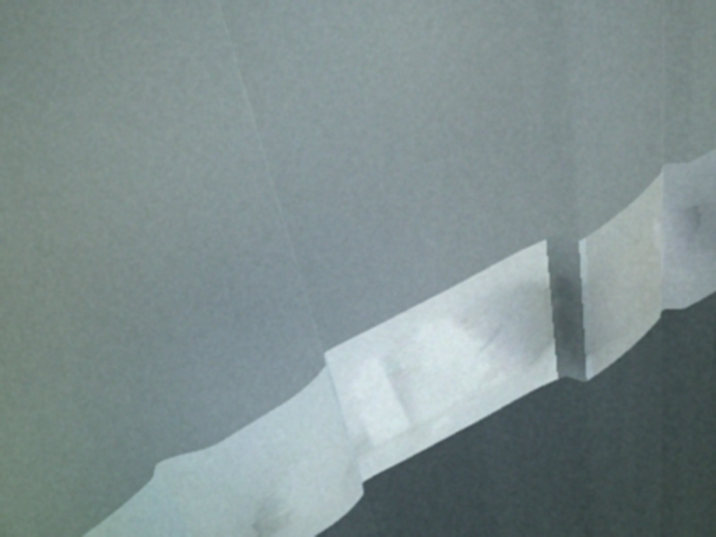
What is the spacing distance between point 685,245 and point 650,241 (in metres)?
0.03

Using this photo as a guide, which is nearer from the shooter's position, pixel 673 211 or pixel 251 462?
pixel 251 462

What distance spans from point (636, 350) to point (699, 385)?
105 millimetres

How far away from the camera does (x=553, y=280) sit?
3.001ft

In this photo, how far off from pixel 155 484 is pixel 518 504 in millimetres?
325

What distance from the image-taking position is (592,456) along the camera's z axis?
106.9 centimetres

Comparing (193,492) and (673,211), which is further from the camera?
(673,211)

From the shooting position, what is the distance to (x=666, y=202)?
3.042 ft

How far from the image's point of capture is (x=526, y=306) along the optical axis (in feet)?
3.03

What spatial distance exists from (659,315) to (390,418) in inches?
7.14

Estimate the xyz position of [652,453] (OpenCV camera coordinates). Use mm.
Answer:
(195, 123, 1136)

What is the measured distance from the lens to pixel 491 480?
3.446ft

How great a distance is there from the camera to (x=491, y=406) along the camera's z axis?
3.228 feet

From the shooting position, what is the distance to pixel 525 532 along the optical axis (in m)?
1.13

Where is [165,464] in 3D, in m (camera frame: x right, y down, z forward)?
(-0.095, 0.097, 0.844)

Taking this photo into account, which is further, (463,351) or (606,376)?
(606,376)

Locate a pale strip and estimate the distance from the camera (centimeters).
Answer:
[397,382], 91.6 centimeters

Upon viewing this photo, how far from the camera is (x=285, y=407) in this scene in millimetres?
853
